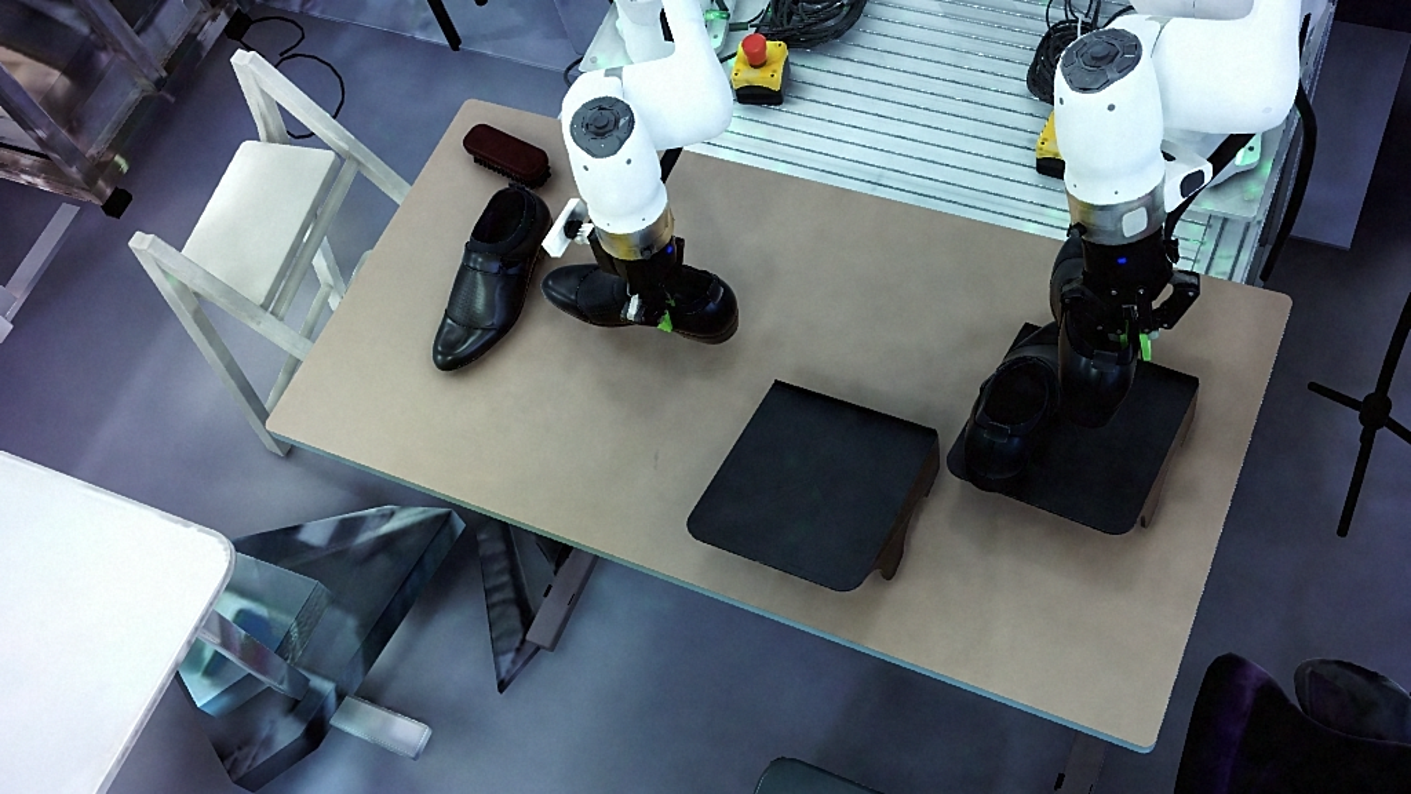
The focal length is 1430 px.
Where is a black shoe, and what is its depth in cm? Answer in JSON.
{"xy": [702, 316], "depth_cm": 172.2}
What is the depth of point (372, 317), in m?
1.985
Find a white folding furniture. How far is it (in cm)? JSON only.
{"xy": [256, 190], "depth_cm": 246.2}
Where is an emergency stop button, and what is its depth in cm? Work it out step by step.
Position in the image: (754, 68)
Edges: (753, 104), (768, 41)
Apparent span = sqrt((768 - 753)**2 + (104 - 41)**2) = 65 px
True span ~ 9.7 cm
Depth = focal length * true span / apparent span = 1430 * 9.7 / 65 = 213.4 cm
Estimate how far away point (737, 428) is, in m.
1.787
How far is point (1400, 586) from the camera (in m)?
2.403
